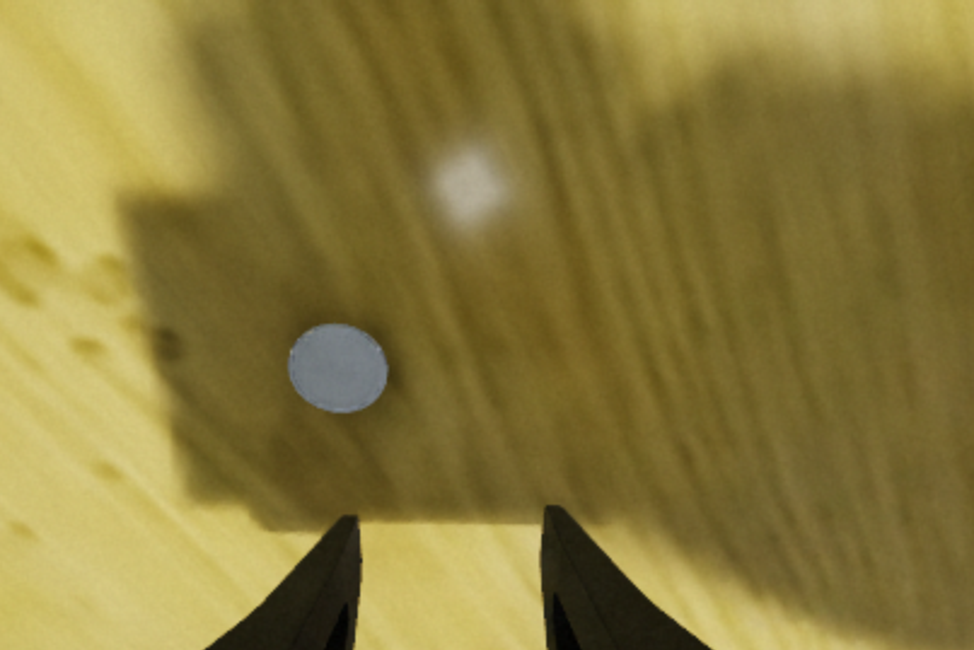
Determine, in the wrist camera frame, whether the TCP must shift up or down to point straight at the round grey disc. Up.
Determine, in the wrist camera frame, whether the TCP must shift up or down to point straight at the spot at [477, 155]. Up.
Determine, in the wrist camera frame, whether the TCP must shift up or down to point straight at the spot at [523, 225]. Up.
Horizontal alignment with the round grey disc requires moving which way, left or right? Left.
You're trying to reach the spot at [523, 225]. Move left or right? Right.
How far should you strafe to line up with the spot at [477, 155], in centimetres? Right 0.4 cm.
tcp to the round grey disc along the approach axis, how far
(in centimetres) 2.0 cm.
